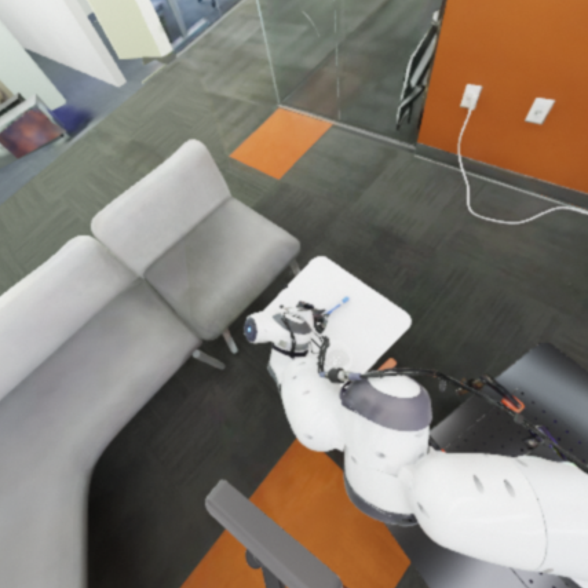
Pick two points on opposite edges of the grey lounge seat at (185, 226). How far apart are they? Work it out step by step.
Real size ≈ 75.8 cm
Endpoints: (139, 180), (255, 297)
Size in pixels = √((255 - 139)² + (297 - 180)²) = 165 px
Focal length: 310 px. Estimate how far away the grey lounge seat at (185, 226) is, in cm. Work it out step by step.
Distance = focal length · real size / size in pixels = 310 · 75.8 / 165 = 142.4 cm
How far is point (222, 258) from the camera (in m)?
1.546
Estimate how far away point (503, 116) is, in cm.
157.0
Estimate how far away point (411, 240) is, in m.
1.813
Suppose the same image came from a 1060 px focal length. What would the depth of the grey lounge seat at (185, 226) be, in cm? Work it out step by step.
Distance = focal length · real size / size in pixels = 1060 · 75.8 / 165 = 487.0 cm
